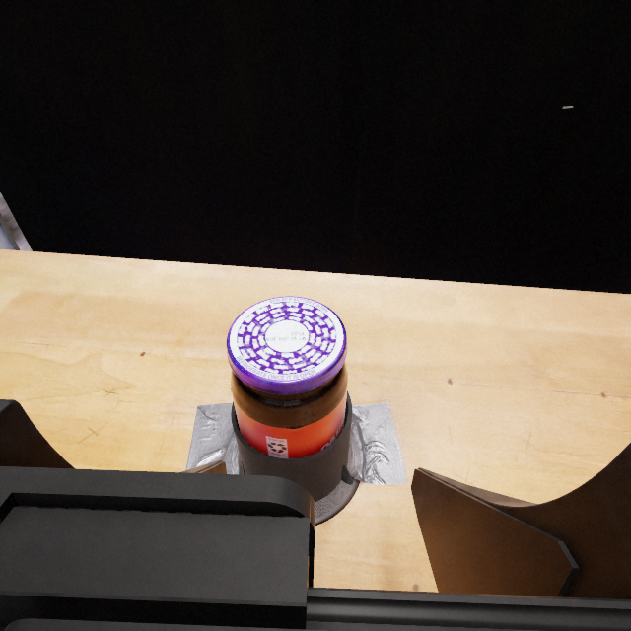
In three-dimensional space, how far apart are point (582, 111) and point (219, 419) in cm? Answer: 64.1 cm
How far back from the lens is point (475, 125) in cm? Answer: 59.1 cm
What is the depth value of point (582, 111) in cm? Answer: 56.0 cm
I want the one farther from the camera, point (471, 389) or point (455, 457). Answer: point (471, 389)
